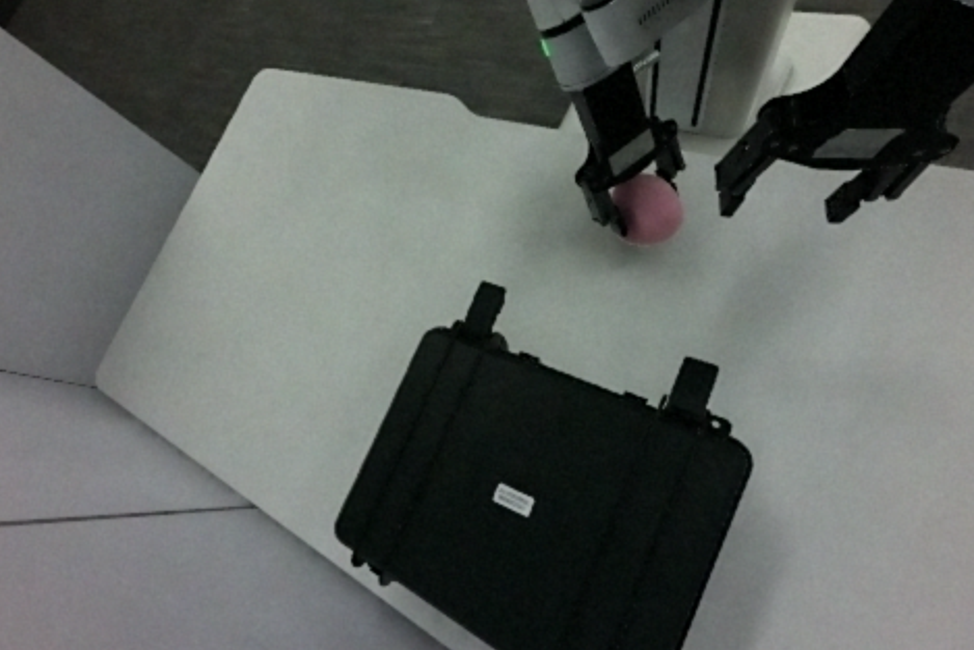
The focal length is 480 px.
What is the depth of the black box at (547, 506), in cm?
34.8
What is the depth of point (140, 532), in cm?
43.9
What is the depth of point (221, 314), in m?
0.704
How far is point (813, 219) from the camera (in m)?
0.454
